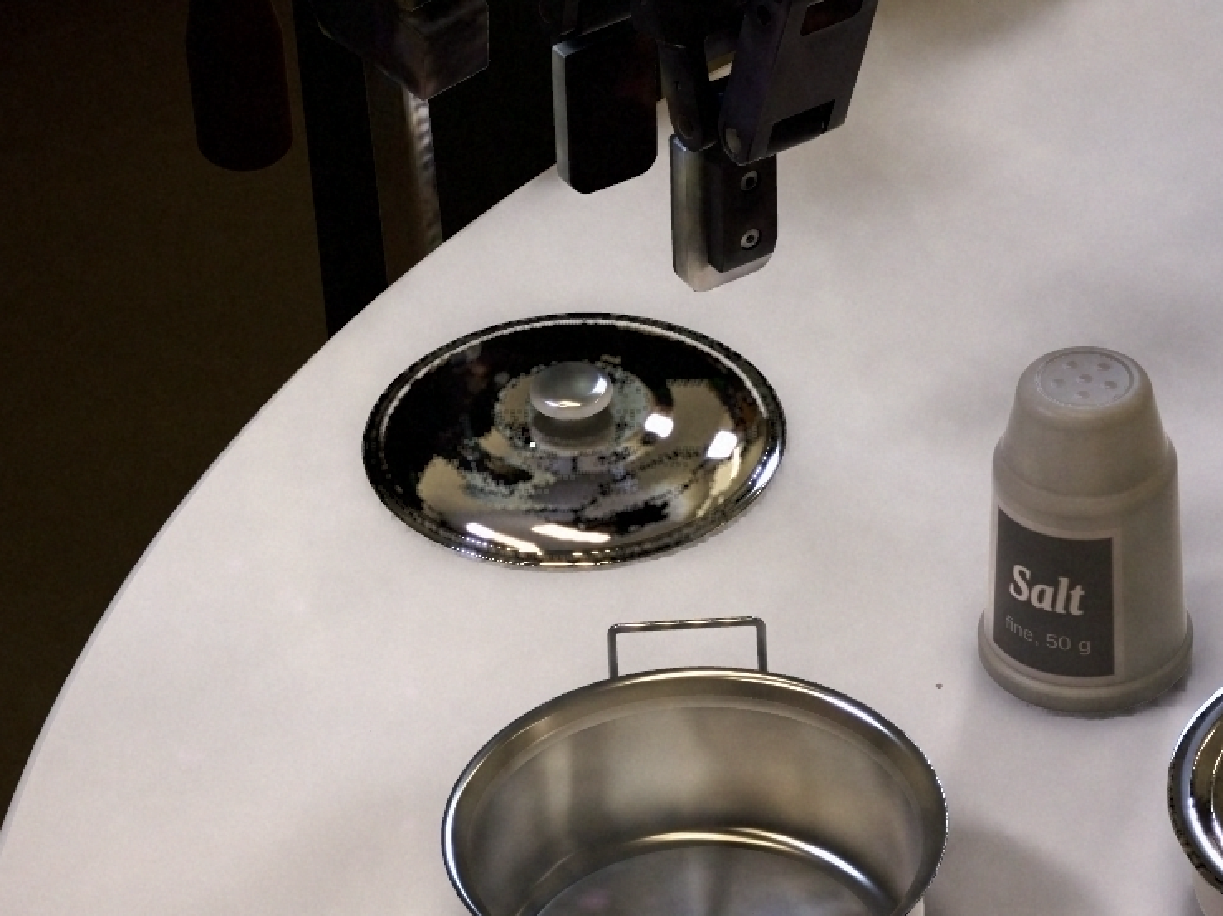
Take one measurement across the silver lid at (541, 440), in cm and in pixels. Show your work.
True size ~ 9.4 cm
Endpoints: (363, 440), (785, 440)
Apparent size = 785 - 363 = 422 px
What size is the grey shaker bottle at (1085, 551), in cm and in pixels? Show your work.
True size ~ 7.8 cm
Endpoints: (1085, 346), (1085, 713)
Apparent size = 713 - 346 = 367 px
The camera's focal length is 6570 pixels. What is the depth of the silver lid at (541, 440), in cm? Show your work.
Depth = focal length * true size / apparent size = 6570 * 9.4 / 422 = 146.3 cm
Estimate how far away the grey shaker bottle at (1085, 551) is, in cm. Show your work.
Depth = focal length * true size / apparent size = 6570 * 7.8 / 367 = 139.6 cm
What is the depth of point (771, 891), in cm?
133.8
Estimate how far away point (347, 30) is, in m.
1.529
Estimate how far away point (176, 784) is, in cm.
137.7
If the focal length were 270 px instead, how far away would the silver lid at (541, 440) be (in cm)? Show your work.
Depth = focal length * true size / apparent size = 270 * 9.4 / 422 = 6.0 cm
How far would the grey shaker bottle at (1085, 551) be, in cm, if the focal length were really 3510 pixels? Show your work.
Depth = focal length * true size / apparent size = 3510 * 7.8 / 367 = 74.6 cm
